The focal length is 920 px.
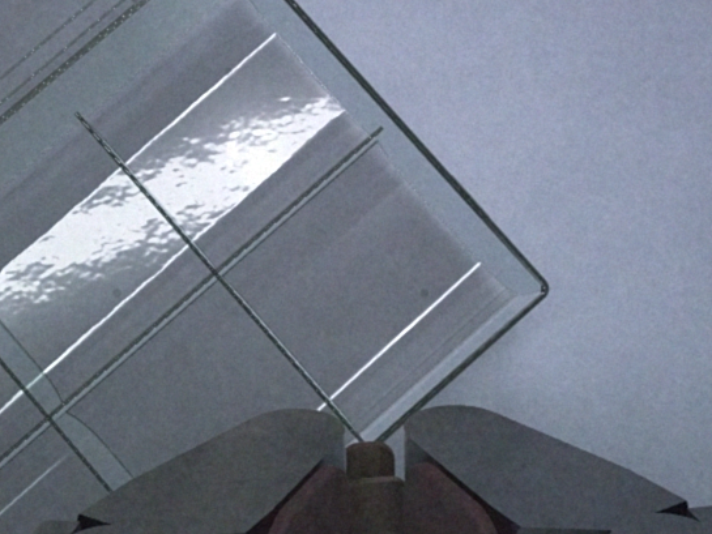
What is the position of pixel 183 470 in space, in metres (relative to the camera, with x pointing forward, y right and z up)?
(0.165, -0.031, -0.036)

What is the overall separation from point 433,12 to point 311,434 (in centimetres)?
14.8

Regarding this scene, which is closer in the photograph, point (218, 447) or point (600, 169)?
point (218, 447)

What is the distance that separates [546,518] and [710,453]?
144mm

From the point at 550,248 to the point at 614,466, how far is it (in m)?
0.117

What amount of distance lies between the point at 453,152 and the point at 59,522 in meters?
0.165

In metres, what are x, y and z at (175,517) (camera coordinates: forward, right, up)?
(0.149, -0.029, -0.041)

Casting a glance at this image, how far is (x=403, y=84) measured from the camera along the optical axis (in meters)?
0.273

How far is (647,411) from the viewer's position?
0.888ft

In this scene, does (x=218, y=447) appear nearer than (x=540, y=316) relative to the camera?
Yes

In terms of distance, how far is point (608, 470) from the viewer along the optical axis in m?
0.162

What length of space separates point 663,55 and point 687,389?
0.099 metres

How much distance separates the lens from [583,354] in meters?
0.271

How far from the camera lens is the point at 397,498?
0.614 ft

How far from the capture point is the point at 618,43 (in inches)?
10.85

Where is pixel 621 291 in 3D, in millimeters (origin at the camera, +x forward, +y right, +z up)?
(272, 78, -7)

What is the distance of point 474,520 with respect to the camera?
152mm

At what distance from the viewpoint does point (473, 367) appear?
0.884ft

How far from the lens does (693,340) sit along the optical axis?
10.72 inches
